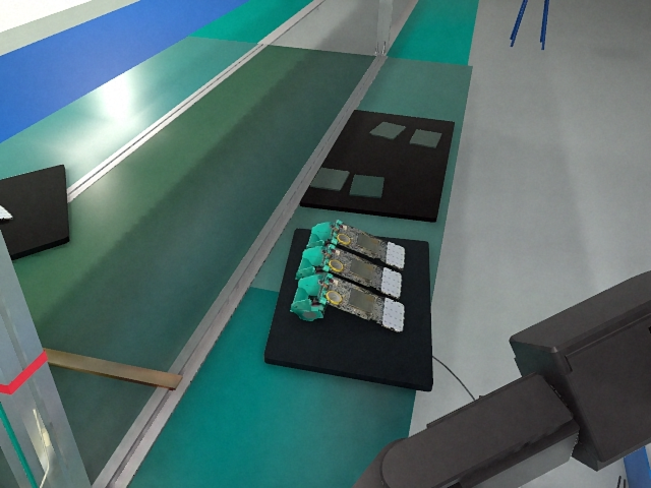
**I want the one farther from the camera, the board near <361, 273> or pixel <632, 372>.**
The board near <361, 273>.

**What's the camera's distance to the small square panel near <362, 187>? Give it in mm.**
1257 mm.

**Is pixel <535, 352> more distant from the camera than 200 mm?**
Yes.

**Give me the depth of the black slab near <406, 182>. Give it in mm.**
1291 mm.

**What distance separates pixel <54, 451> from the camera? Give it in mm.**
519 mm.

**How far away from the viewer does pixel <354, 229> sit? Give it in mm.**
1055 mm.

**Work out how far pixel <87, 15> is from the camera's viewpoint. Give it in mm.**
403 mm.

